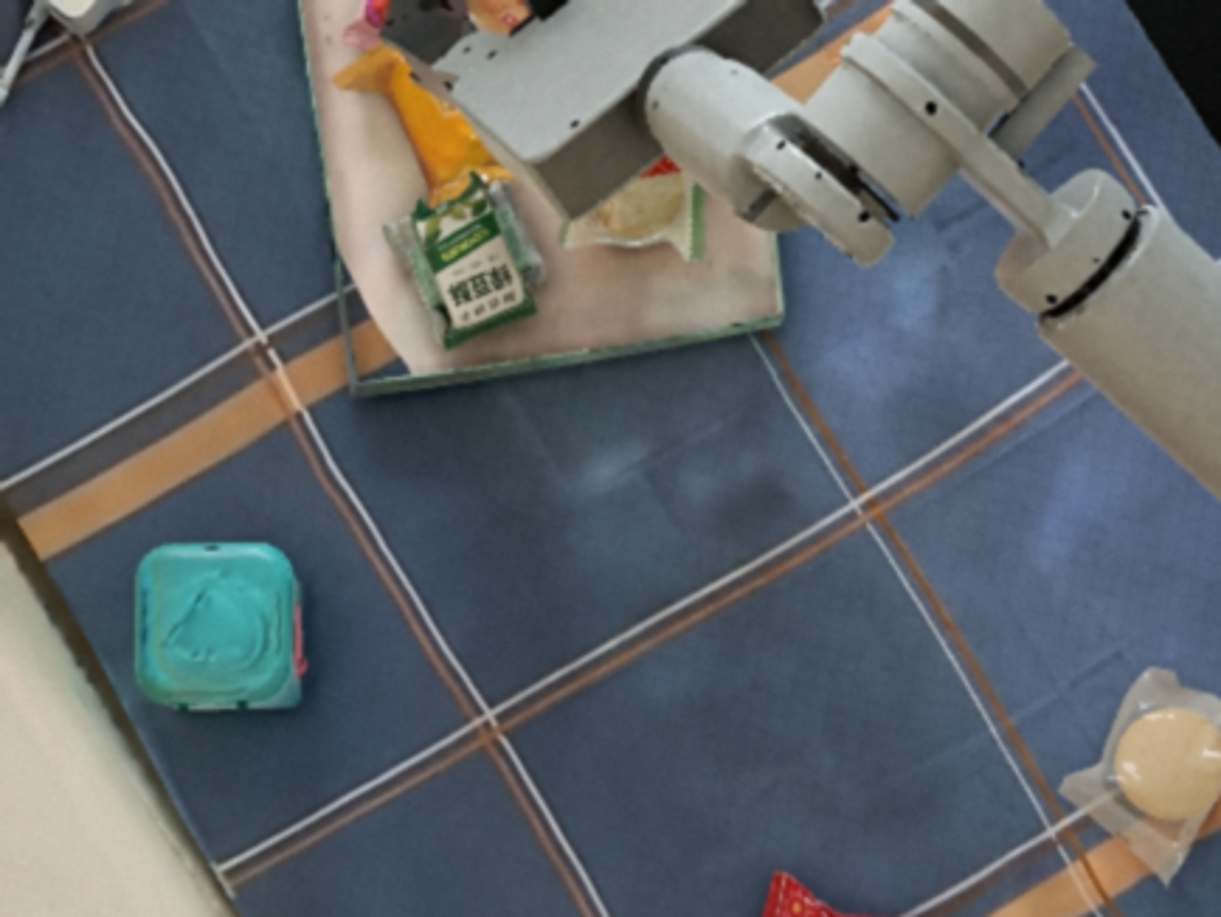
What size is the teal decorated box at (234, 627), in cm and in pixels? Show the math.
True size ≈ 8.6 cm
Edges: (135, 627), (301, 627)
Size in pixels = 301 - 135 = 166 px
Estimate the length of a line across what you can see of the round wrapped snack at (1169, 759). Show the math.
True size ≈ 8.9 cm
Edges: (1110, 832), (1218, 700)
Size in pixels = √((1218 - 1110)² + (832 - 700)²) = 171 px
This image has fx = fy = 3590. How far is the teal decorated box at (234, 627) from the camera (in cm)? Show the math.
Depth = focal length × true size / size in pixels = 3590 × 8.6 / 166 = 186.0 cm
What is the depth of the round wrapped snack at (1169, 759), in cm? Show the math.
Depth = focal length × true size / size in pixels = 3590 × 8.9 / 171 = 186.8 cm
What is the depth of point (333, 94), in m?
1.956
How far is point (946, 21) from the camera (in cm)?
145.1
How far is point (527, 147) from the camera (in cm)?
162.3
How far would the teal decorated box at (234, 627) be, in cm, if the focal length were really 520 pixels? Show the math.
Depth = focal length × true size / size in pixels = 520 × 8.6 / 166 = 26.9 cm
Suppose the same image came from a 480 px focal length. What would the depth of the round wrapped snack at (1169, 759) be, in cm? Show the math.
Depth = focal length × true size / size in pixels = 480 × 8.9 / 171 = 25.0 cm
